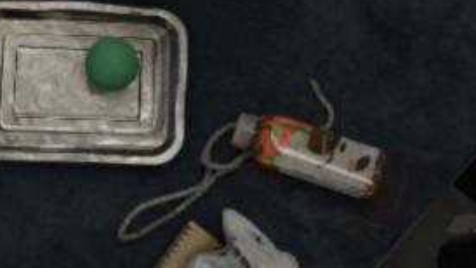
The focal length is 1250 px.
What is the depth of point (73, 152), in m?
1.450
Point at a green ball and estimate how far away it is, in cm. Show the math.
Pixel: (106, 60)
Edge pixels: (93, 45), (131, 83)
Apparent span = √((131 - 93)² + (83 - 45)²) = 54 px
Physical span ≈ 6.2 cm
Depth = focal length × physical span / apparent span = 1250 × 6.2 / 54 = 143.5 cm
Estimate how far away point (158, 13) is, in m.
1.508
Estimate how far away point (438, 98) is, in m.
1.554
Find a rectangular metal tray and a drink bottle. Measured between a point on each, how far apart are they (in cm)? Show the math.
Rectangular metal tray: at (2, 122), depth ≈ 146.2 cm
Drink bottle: at (325, 148), depth ≈ 145.5 cm
Gap in the image plane ≈ 37.7 cm
Depth gap = 146.2 - 145.5 = 0.7 cm
Distance = √(gap in the image plane² + depth gap²) = √(37.7² + 0.7²) = 37.7 cm
